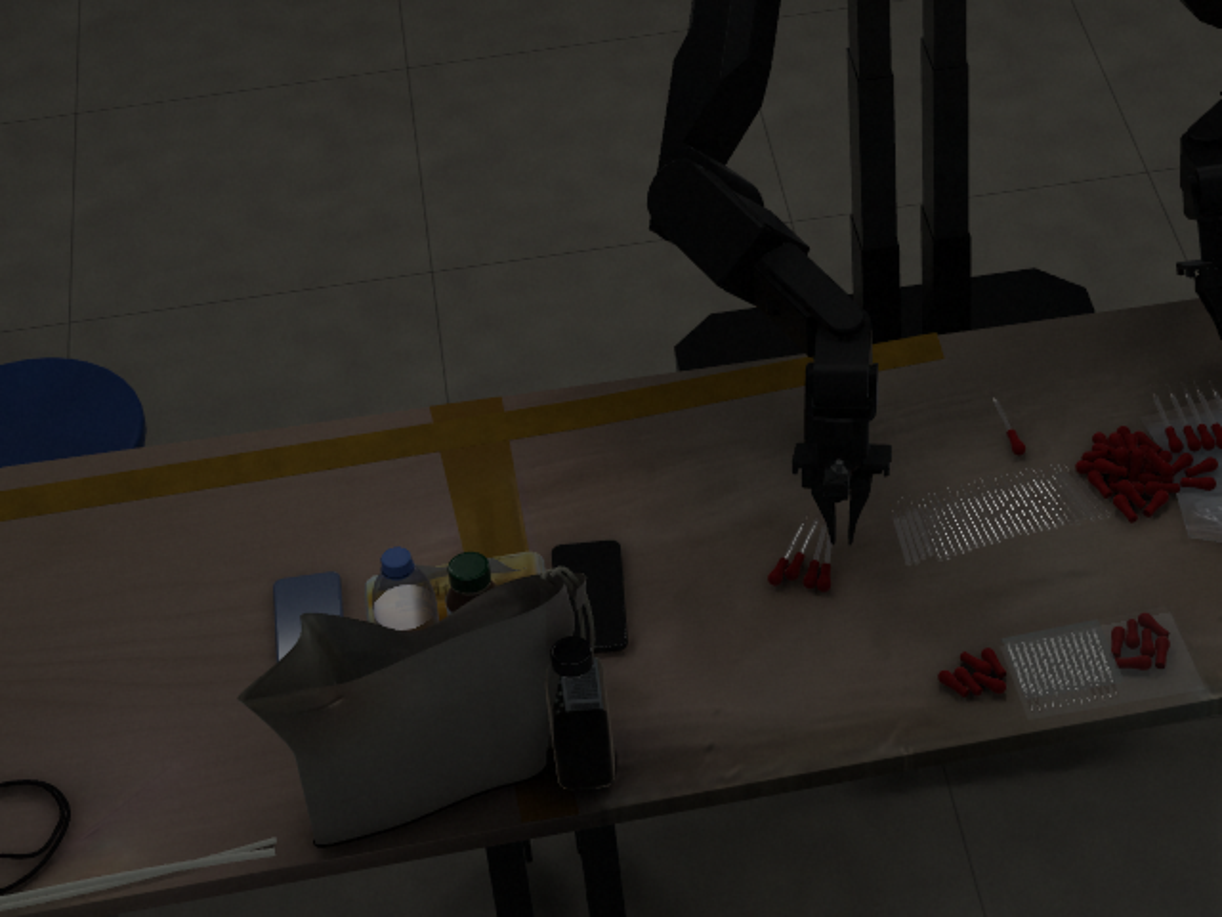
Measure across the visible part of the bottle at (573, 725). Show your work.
Actual span ≈ 6.1 cm
Edge pixels: (550, 728), (610, 721)
Span in pixels = √((610 − 550)² + (728 − 721)²) = 60 px
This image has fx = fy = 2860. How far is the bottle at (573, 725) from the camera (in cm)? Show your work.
Distance = focal length × actual span ÷ span in pixels = 2860 × 6.1 ÷ 60 = 290.8 cm
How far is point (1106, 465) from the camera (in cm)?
313.1
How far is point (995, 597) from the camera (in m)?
3.029
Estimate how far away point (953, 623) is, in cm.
300.5
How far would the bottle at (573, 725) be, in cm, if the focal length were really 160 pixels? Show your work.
Distance = focal length × actual span ÷ span in pixels = 160 × 6.1 ÷ 60 = 16.3 cm
